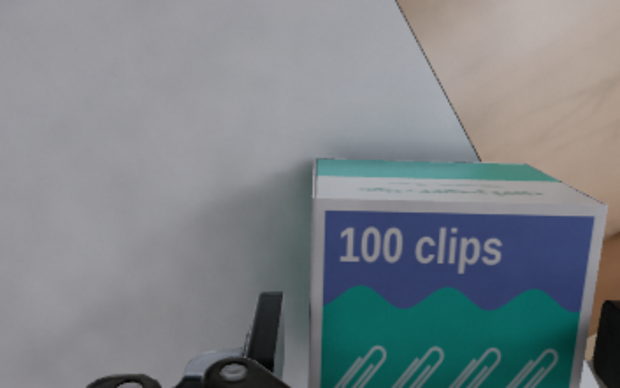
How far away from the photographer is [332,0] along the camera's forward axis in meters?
0.18

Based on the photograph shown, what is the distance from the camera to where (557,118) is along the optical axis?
34.7 cm

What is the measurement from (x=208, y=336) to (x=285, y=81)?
0.10 metres

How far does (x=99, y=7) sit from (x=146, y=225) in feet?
0.24

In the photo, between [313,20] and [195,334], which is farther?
[195,334]

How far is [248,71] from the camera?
0.623 feet

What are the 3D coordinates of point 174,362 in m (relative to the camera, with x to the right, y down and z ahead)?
(-0.051, 0.064, 0.215)

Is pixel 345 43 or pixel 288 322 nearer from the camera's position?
pixel 345 43

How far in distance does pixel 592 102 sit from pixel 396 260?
262 mm

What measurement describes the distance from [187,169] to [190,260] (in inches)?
1.31

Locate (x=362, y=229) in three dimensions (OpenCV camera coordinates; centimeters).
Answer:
(1.3, 0.9, 14.1)

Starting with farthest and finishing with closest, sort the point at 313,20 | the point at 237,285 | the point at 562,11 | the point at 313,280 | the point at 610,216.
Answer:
the point at 610,216 → the point at 562,11 → the point at 237,285 → the point at 313,20 → the point at 313,280

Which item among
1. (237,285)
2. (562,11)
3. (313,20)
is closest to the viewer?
(313,20)

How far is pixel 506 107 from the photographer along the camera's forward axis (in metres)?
0.35

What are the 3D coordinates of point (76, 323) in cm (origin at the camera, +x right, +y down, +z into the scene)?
(-8.6, 4.8, 21.2)

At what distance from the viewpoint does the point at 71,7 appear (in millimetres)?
186

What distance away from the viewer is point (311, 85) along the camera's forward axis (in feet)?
0.62

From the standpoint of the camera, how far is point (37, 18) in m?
0.19

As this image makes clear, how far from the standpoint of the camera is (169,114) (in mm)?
194

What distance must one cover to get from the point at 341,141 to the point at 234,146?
3.7cm

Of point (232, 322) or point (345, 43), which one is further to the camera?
point (232, 322)

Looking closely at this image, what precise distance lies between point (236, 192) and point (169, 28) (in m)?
0.06

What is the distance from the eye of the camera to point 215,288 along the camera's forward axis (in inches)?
8.18
